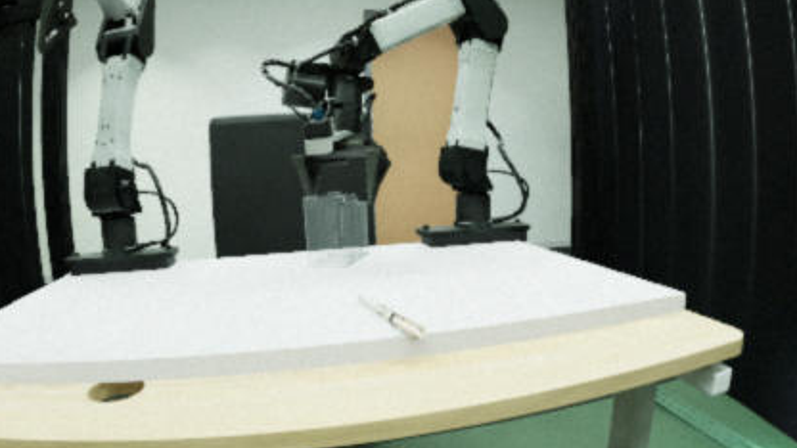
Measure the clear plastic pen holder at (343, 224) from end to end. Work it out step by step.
True size ≈ 10.7 cm
Endpoints: (335, 191), (335, 267)
Size in pixels = 267 − 191 = 76 px
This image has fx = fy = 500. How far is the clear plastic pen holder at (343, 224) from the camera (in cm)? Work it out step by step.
Depth = focal length × true size / size in pixels = 500 × 10.7 / 76 = 70.4 cm
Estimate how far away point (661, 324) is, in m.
0.455
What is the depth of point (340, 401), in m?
0.332
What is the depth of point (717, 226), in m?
1.551
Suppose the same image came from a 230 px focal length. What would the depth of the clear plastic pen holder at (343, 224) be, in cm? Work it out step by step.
Depth = focal length × true size / size in pixels = 230 × 10.7 / 76 = 32.4 cm
